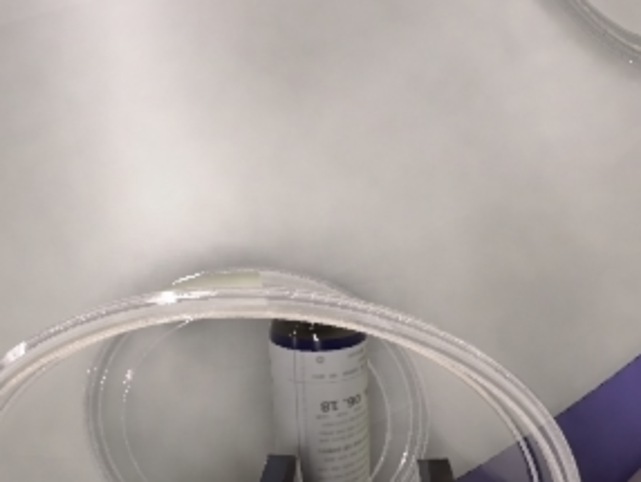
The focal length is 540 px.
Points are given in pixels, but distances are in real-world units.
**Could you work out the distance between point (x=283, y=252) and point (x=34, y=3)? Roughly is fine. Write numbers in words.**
Ten centimetres.

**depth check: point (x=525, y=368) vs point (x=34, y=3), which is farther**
Point (x=525, y=368).

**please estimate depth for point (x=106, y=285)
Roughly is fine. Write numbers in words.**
Fourteen centimetres.

